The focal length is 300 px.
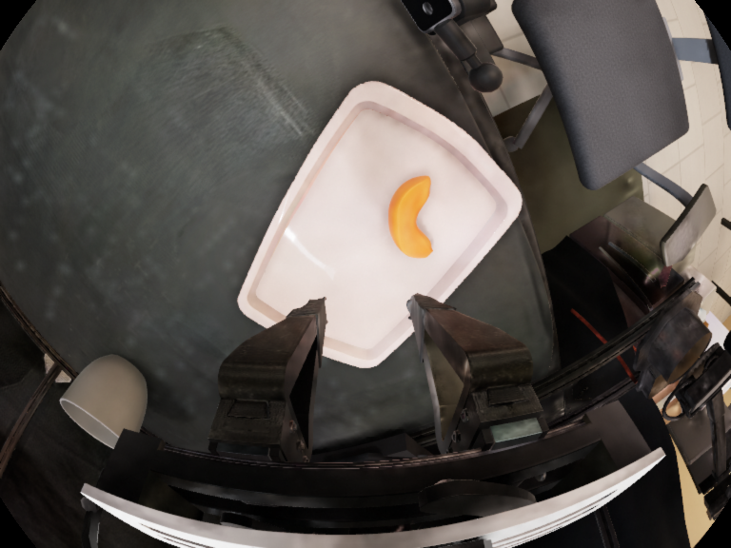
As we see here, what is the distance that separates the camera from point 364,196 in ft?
0.664

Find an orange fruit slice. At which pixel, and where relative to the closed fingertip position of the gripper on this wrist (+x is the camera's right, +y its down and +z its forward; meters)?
(401,213), offset (0.022, -0.053, 0.037)

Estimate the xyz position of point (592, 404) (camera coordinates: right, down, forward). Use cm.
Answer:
(40.3, 23.2, 37.8)

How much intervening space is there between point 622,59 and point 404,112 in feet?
2.152

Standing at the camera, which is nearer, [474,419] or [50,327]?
[474,419]

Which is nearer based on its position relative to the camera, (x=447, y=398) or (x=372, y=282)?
(x=447, y=398)

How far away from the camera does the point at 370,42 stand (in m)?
0.147

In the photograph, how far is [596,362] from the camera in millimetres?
292

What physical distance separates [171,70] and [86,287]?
0.914 feet

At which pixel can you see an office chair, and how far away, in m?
(582, 58), 0.354 m

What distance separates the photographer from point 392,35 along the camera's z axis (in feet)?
0.472

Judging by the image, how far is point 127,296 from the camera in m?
0.251

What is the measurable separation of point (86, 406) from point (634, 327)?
0.707 metres

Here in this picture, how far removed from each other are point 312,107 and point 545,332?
30.9 centimetres

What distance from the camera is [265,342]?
9.1 centimetres

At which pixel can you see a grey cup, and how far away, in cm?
[91,395], 22.6 cm

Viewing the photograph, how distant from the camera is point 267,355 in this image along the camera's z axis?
81mm

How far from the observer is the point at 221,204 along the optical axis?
20.4cm

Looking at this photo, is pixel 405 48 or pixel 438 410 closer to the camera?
pixel 438 410

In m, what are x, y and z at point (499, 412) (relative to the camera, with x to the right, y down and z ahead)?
(0.034, 0.036, 0.065)
